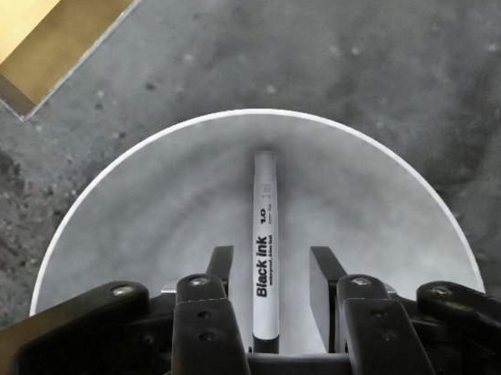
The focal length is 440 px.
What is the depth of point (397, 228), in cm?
20.4
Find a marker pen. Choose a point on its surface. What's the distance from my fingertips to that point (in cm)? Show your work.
Where the fingertips would meet: pixel (271, 272), depth ~ 15.9 cm
Marker pen: pixel (269, 314), depth ~ 20.0 cm
Ahead = object depth - fingertip depth = 20.0 - 15.9 = 4.1 cm
Right of the fingertips ~ 0.1 cm
Down from the fingertips ~ 3.3 cm
Straight-line distance = sqrt(ahead**2 + right**2 + down**2) = sqrt(4.1**2 + 0.1**2 + 3.3**2) = 5.3 cm
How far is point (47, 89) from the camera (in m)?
0.393
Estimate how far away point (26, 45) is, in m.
0.313
